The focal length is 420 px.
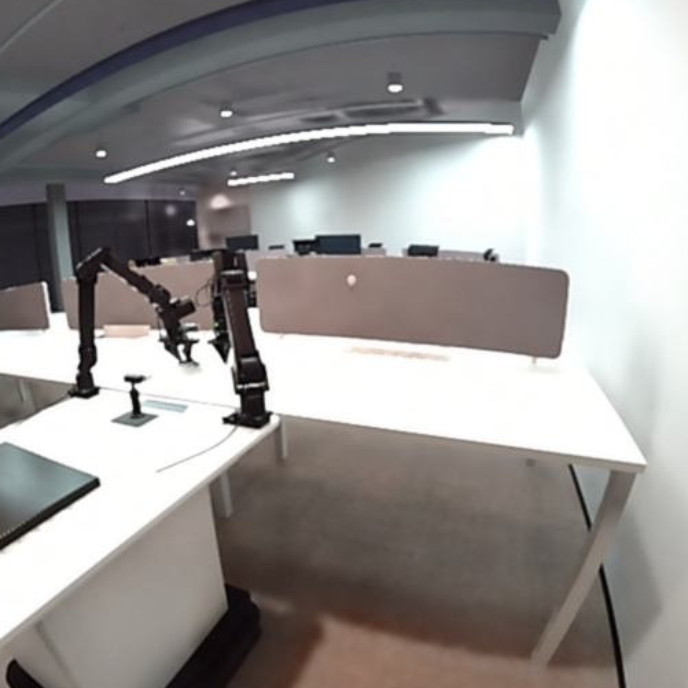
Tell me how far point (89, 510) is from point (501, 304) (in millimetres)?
1355

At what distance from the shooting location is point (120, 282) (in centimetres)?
195.2

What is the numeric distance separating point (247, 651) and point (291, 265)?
4.504 ft

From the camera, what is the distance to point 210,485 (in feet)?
6.391

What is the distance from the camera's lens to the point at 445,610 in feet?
3.923

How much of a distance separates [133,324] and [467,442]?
1790mm

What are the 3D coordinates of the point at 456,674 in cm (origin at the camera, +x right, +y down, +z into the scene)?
(37.0, 94.9, 93.3)

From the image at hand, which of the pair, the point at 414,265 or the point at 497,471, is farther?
the point at 497,471

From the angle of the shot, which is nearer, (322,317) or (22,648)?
(22,648)

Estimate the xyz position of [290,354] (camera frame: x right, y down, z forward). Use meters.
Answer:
(-0.190, 0.038, 1.485)

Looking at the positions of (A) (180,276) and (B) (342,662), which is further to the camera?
(A) (180,276)

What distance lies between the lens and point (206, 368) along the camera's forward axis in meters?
1.341

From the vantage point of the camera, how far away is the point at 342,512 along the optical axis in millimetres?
1759

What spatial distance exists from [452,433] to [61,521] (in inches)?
30.54

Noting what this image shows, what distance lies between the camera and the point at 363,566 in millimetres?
1423

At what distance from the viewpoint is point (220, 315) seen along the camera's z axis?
49.64 inches

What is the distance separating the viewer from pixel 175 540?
787 mm
